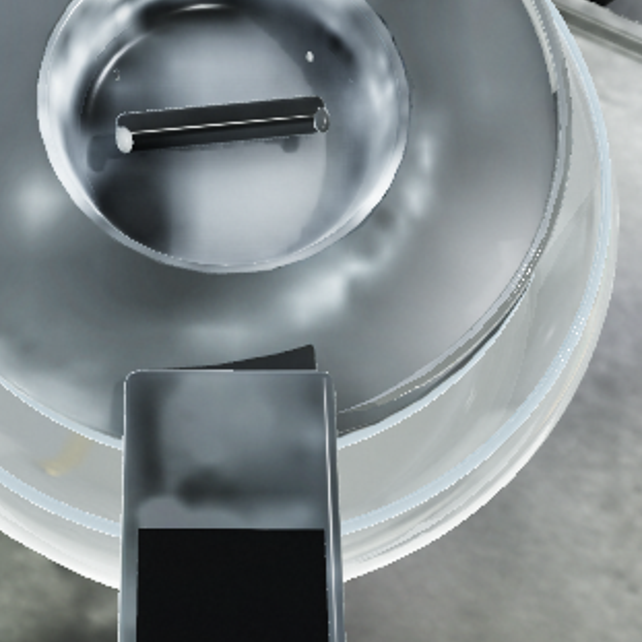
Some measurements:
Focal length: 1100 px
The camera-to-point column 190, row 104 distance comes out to 0.158 m.
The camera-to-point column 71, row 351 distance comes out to 0.134 m.
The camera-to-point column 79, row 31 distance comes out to 0.149 m.
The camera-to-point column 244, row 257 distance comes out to 0.152 m.
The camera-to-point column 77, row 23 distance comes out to 0.147 m.
